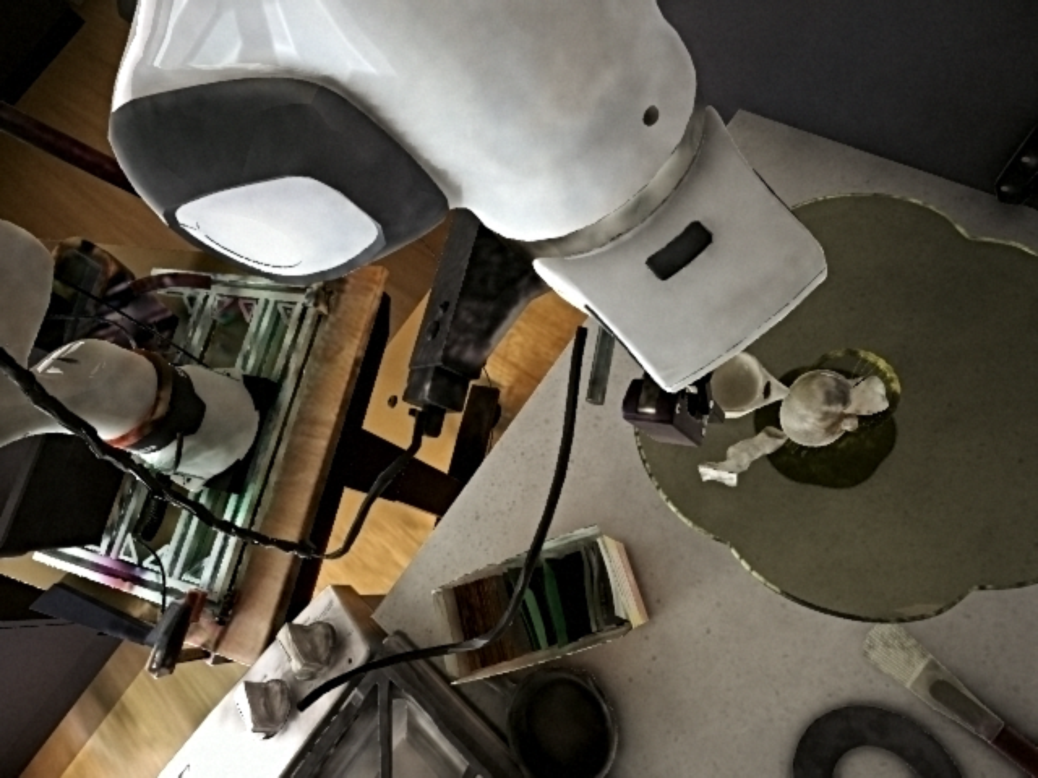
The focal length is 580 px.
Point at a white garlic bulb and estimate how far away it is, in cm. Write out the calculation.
Pixel: (814, 407)
Edges: (834, 371), (834, 440)
Apparent size = 440 - 371 = 69 px
True size ≈ 4.5 cm
Depth = focal length × true size / apparent size = 580 × 4.5 / 69 = 37.8 cm
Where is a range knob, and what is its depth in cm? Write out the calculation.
Pixel: (305, 644)
Edges: (306, 625), (308, 680)
Apparent size = √((308 - 306)² + (680 - 625)²) = 55 px
True size ≈ 5.1 cm
Depth = focal length × true size / apparent size = 580 × 5.1 / 55 = 53.8 cm
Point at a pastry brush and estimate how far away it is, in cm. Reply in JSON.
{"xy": [969, 712], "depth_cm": 42.0}
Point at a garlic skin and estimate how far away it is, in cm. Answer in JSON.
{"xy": [742, 462], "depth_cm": 41.6}
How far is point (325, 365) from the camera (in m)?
0.91
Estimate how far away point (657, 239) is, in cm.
18.7
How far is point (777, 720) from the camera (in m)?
0.46
